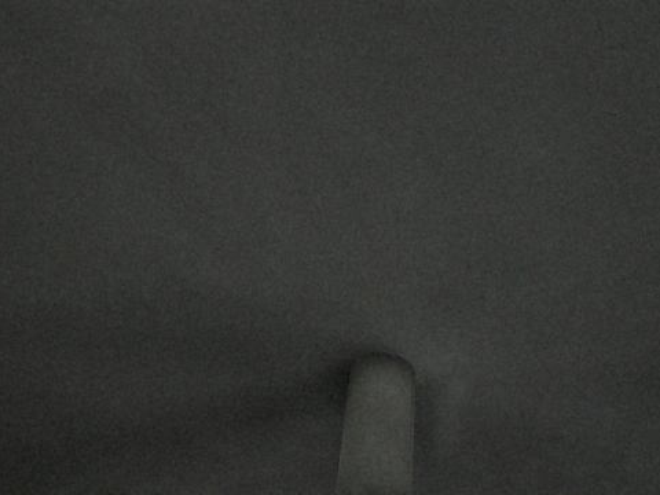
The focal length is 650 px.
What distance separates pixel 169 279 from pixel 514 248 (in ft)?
0.116

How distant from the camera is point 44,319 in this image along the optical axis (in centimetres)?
7.6

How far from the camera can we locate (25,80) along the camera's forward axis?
5.4cm

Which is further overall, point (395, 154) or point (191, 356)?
point (191, 356)

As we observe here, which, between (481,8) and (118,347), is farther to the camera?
(118,347)

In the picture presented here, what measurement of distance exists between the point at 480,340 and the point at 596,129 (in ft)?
0.092

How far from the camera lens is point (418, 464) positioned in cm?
9.0

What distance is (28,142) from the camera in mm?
58

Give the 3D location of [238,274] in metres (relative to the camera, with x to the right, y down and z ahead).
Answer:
(-0.009, 0.003, 0.067)

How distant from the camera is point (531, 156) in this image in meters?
0.053

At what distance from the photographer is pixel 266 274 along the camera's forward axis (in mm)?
67

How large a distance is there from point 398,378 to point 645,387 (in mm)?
28

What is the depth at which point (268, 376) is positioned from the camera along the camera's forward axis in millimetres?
79

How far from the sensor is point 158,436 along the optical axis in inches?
3.65

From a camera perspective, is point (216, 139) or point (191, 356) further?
point (191, 356)

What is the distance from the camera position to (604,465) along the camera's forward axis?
0.278 feet

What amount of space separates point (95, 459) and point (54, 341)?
29 millimetres

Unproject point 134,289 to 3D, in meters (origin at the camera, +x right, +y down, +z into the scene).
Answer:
(-0.021, 0.005, 0.071)

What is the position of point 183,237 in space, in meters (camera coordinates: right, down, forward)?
(-0.014, -0.001, 0.064)

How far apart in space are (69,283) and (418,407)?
0.142ft
